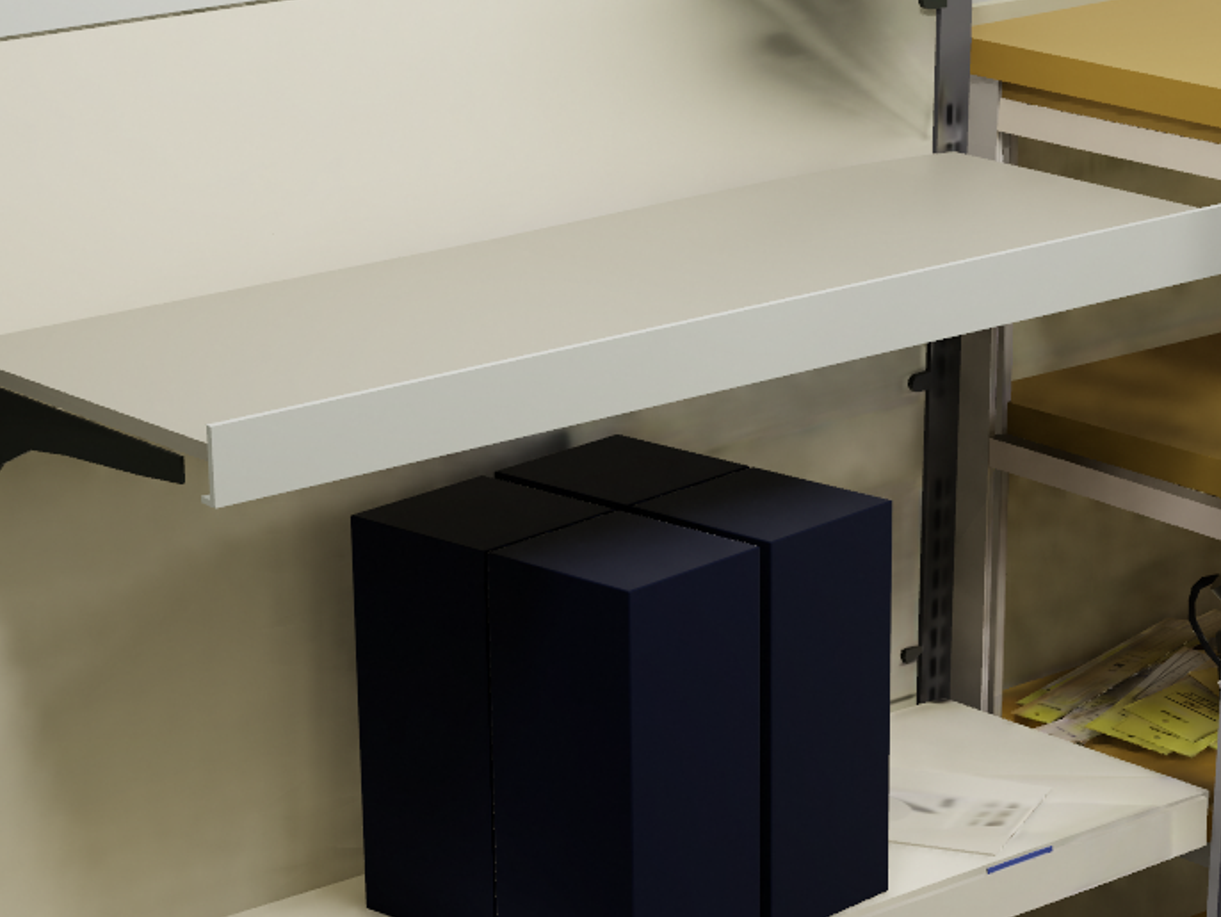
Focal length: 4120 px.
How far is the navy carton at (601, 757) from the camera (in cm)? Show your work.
True size ~ 18.3 cm
Edges: (493, 757), (760, 757)
Size in pixels = 760 - 493 = 267 px
Depth = focal length * true size / size in pixels = 4120 * 18.3 / 267 = 282.4 cm
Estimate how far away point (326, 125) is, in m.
2.827
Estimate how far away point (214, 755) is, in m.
2.922
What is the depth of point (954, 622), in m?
3.389
